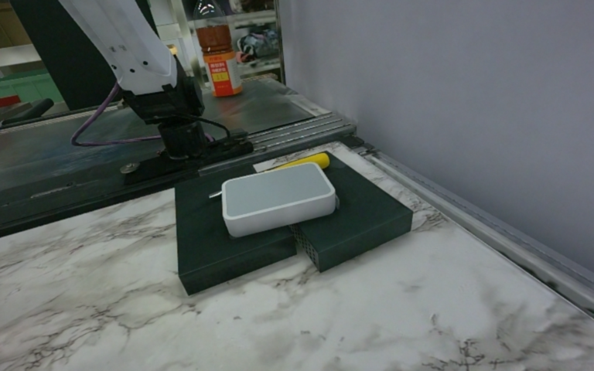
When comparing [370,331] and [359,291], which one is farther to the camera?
[359,291]

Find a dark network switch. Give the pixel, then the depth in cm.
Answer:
[202,230], 26.9 cm

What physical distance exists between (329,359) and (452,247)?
5.76 inches

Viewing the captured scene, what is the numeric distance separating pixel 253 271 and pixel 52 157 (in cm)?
54.7

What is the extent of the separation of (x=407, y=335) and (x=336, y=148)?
0.980ft

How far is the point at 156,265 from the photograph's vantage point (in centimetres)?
27.5

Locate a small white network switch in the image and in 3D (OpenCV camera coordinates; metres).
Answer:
[297,203], at (0.000, 0.016, 0.251)

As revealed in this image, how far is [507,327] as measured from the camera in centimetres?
18.9

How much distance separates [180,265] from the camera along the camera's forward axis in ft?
0.77

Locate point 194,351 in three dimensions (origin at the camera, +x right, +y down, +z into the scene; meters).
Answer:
(-0.072, 0.117, 0.200)

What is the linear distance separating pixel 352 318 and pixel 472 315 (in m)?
0.08

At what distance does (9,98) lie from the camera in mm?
995

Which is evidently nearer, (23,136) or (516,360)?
(516,360)

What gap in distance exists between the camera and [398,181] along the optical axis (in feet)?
1.24

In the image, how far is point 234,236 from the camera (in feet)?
0.84

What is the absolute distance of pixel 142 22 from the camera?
11.90 inches

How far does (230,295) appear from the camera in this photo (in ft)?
0.78

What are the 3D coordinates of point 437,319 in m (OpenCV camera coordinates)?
(0.099, 0.094, 0.199)

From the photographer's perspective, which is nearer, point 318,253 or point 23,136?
point 318,253
